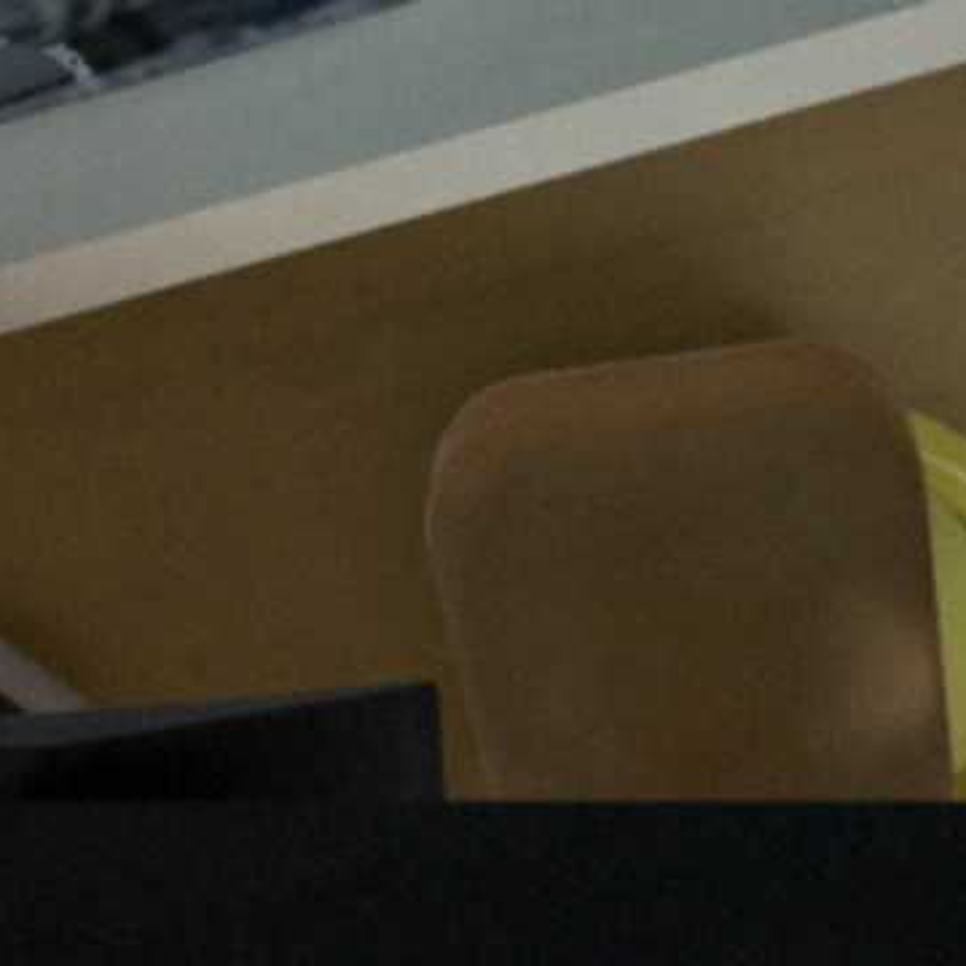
what correction lines the end effector up with pixel (x=811, y=232)? horizontal and vertical The offset is 0.001 m to the right and 0.037 m up.
pixel (x=81, y=387) less than 0.2 m from the end effector fingertips
Answer yes or no. Yes
After going 0.02 m forward, am I still short of pixel (x=811, y=232)? Answer yes or no. Yes
